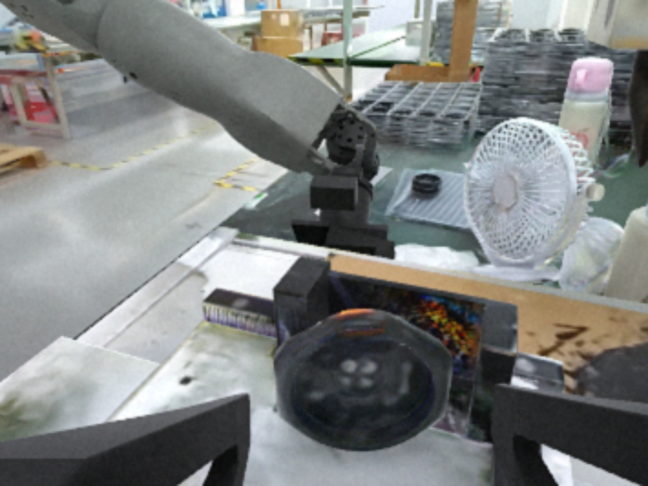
The z-distance from the camera to the round black housing at (378, 379) is 5.7 in.
The 3D distance between the white desk fan at (521, 170) and the cream bottle at (585, 88) comes to 16.5 in.
How much farther the cream bottle at (585, 88) is than the spot at pixel (73, 346) from the camera: 21.3 in.
